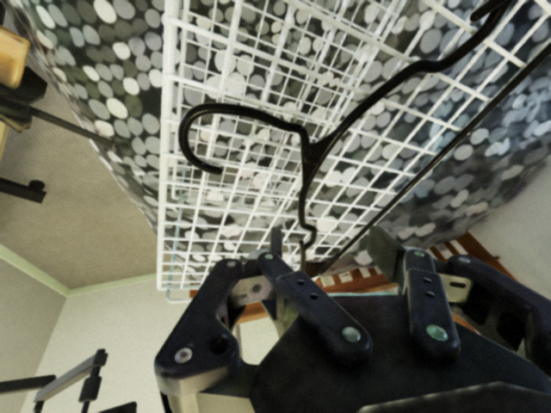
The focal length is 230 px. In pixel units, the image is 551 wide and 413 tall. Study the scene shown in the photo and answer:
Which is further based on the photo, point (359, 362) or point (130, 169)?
point (130, 169)

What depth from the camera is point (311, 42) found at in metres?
0.468

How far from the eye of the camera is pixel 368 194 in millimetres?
849

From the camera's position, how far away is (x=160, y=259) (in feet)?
0.892

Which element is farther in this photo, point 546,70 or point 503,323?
point 546,70

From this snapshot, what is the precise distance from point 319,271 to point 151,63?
19.35 inches

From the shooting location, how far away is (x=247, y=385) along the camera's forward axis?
68 millimetres

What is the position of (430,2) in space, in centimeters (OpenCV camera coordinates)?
(8.7, -11.5, 13.2)

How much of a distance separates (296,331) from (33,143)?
170.3 centimetres

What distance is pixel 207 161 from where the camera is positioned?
0.587 feet

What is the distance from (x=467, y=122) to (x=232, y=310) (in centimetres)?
93.6

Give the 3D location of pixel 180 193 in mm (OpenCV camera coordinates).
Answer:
(-196, -27, 482)

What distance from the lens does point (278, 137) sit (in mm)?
612

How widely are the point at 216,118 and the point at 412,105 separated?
26.53 inches

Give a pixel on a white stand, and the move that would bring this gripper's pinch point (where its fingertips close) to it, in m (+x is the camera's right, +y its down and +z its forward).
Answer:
(170, 52), offset (-0.090, -0.103, -0.045)

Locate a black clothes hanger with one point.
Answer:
(318, 151)

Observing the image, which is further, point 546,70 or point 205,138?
point 546,70

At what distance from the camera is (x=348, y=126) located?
0.173 metres

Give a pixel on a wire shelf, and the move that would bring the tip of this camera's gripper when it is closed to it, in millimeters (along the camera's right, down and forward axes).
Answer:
(208,46), offset (-116, -216, 117)

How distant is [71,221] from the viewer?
158.2cm
